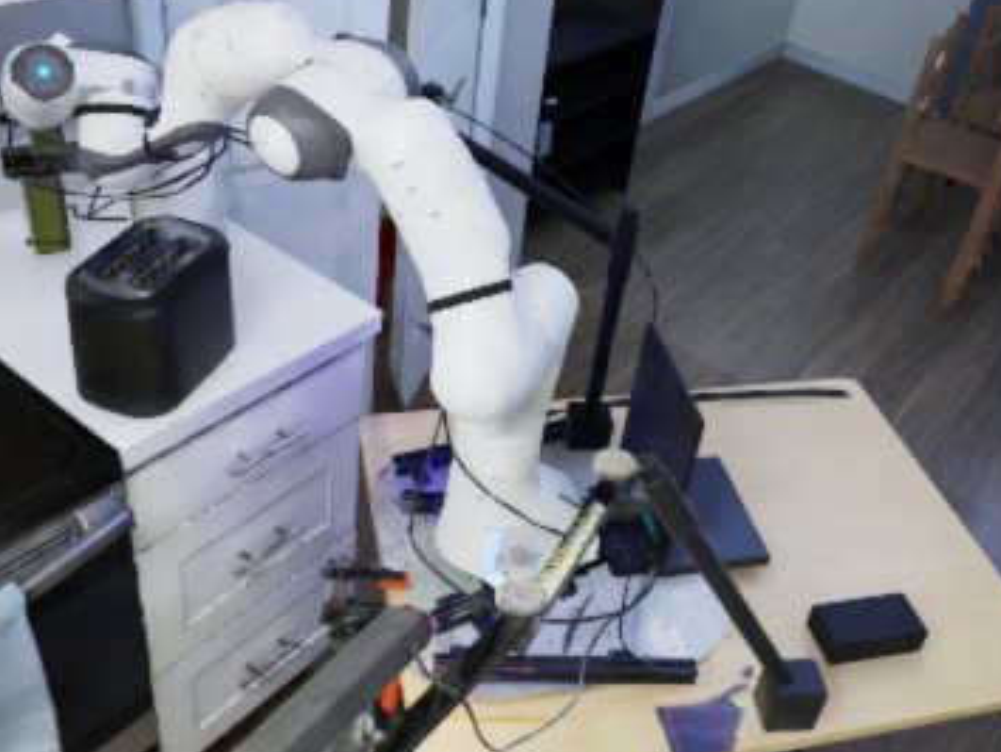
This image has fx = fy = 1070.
Hey, how wide's the black toaster @ (x=159, y=323)?
about 0.23 metres
Depth reading at the black toaster @ (x=159, y=323)?
about 1.40 metres
